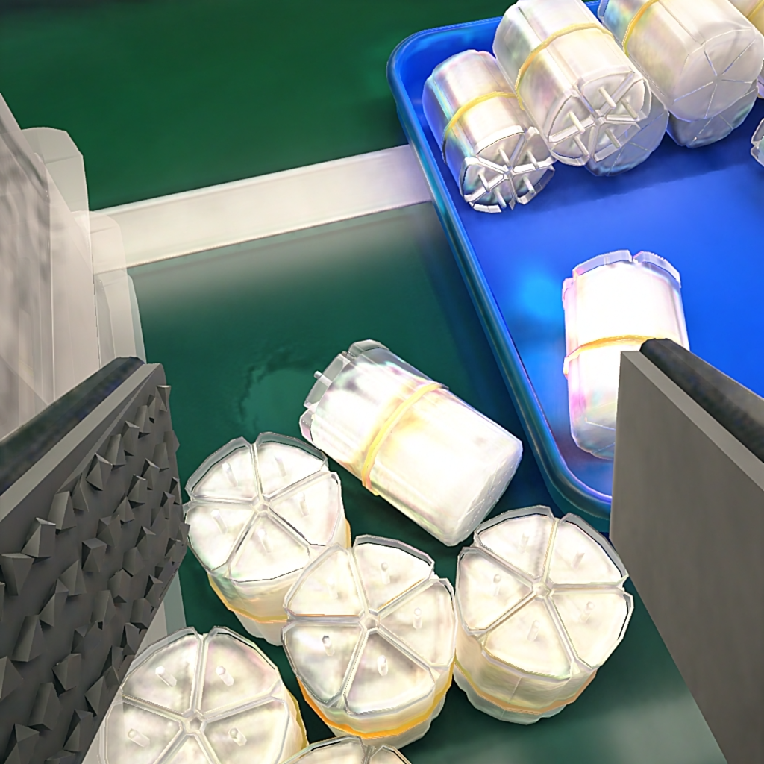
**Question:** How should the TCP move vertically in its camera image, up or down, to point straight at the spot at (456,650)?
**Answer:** Down

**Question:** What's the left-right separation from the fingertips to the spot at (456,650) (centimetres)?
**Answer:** 1.6 cm to the right

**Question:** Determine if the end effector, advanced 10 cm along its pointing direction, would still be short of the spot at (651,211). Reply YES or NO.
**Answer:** YES

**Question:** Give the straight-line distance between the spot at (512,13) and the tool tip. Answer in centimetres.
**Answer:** 25.3 cm

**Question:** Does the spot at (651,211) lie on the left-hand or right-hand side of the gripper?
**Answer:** Right

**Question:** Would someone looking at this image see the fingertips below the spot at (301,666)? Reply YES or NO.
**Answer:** NO

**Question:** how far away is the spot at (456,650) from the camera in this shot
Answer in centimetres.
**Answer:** 19.6 cm

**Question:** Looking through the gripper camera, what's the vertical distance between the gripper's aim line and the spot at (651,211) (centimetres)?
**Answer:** 0.5 cm up

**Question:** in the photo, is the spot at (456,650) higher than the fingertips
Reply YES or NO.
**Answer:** NO

